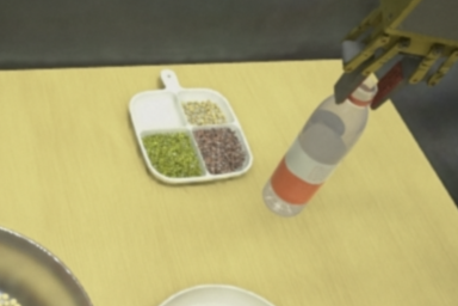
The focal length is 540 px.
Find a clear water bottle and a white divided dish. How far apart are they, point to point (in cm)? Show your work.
Clear water bottle: at (299, 165), depth ≈ 65.1 cm
White divided dish: at (154, 104), depth ≈ 82.2 cm
Difference in the image plane ≈ 21.1 cm
Depth difference = 82.2 - 65.1 = 17.1 cm
Distance = √(difference in the image plane² + depth difference²) = √(21.1² + 17.1²) = 27.2 cm
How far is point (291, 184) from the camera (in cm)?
67.9
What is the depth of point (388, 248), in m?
0.786
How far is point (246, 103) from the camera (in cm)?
87.6
